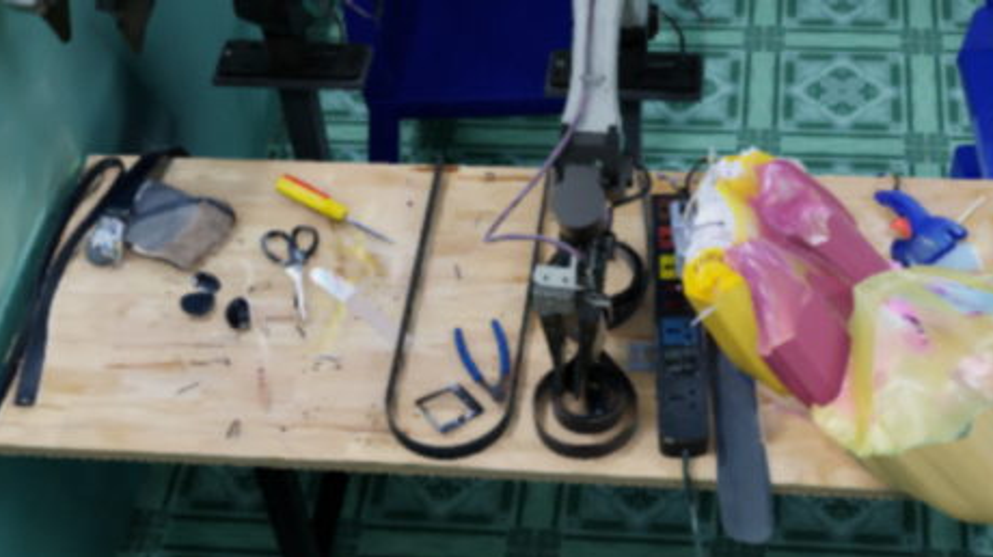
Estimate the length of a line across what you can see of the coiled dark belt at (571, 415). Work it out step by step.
Physical size ≈ 12.6 cm
Opposite edges: (535, 429), (636, 391)
Apparent size = √((636 − 535)² + (429 − 391)²) = 108 px
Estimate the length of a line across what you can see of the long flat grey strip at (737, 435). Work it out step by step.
Physical size ≈ 5.2 cm
Opposite edges: (714, 437), (761, 434)
Apparent size = √((761 − 714)² + (437 − 434)²) = 47 px
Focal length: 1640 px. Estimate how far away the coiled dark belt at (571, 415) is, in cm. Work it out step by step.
Depth = focal length × physical size / apparent size = 1640 × 12.6 / 108 = 191.3 cm
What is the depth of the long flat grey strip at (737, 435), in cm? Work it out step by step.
Depth = focal length × physical size / apparent size = 1640 × 5.2 / 47 = 181.4 cm
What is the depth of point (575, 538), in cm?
237.4
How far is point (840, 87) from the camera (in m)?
3.000
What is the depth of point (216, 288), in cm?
199.2
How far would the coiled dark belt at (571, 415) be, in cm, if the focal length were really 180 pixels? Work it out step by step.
Depth = focal length × physical size / apparent size = 180 × 12.6 / 108 = 21.0 cm
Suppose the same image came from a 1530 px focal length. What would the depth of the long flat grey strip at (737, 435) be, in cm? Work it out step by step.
Depth = focal length × physical size / apparent size = 1530 × 5.2 / 47 = 169.3 cm
